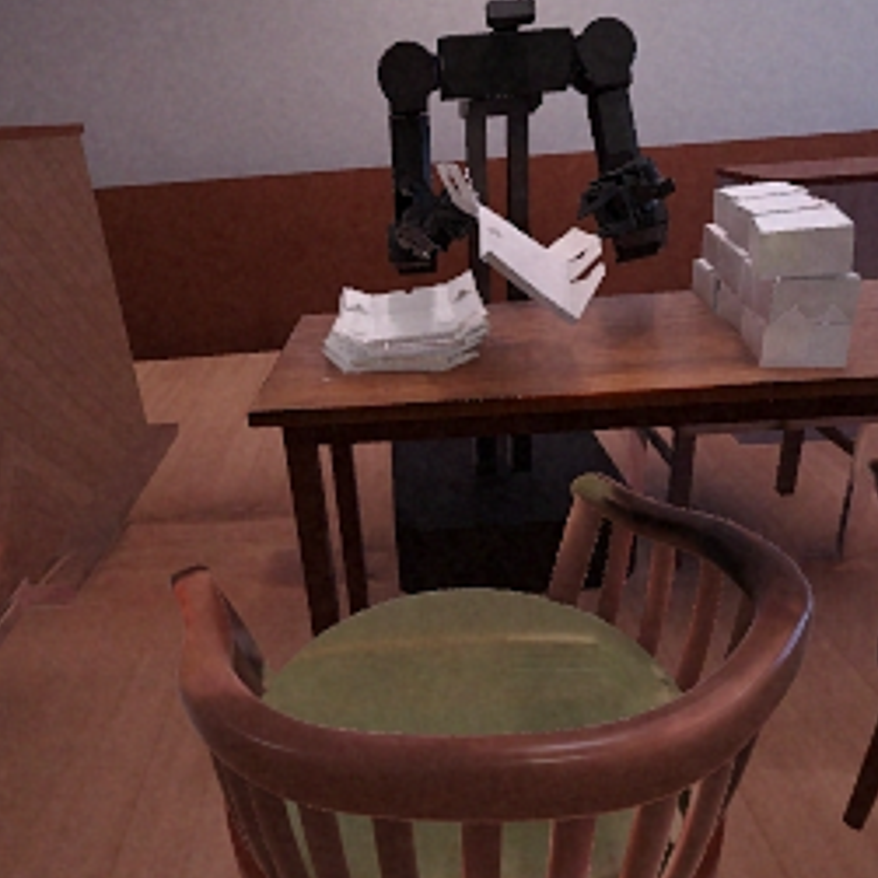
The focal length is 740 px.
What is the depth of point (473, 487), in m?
1.95
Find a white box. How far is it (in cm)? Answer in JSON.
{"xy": [792, 309], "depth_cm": 111.5}
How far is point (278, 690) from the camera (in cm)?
92.0
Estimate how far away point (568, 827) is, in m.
0.49
